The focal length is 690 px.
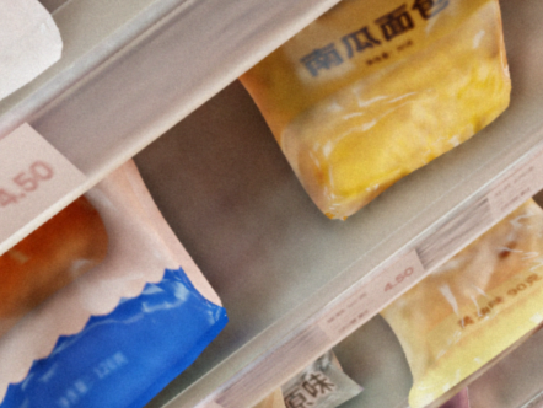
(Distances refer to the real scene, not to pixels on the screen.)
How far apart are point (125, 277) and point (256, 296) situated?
6.6 centimetres

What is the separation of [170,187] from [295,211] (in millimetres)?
82

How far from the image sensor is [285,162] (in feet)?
1.215

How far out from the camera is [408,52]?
339mm

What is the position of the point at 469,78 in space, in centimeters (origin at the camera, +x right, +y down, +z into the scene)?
(9.2, -5.8, 31.9)

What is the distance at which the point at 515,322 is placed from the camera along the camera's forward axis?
17.27 inches

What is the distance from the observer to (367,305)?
12.99 inches

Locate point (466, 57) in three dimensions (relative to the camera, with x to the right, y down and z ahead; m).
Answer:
(0.092, -0.069, 0.325)

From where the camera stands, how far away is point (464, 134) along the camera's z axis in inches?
12.46

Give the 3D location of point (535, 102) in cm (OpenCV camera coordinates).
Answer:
(12.8, -4.9, 33.0)

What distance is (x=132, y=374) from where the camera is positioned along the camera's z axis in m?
0.292

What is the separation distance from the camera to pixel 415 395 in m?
0.445

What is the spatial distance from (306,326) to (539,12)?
203 millimetres

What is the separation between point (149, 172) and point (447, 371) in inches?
9.04

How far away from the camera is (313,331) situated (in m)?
0.322

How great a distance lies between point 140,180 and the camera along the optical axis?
0.378 metres

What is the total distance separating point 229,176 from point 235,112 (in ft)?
0.145

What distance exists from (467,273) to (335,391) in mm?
121
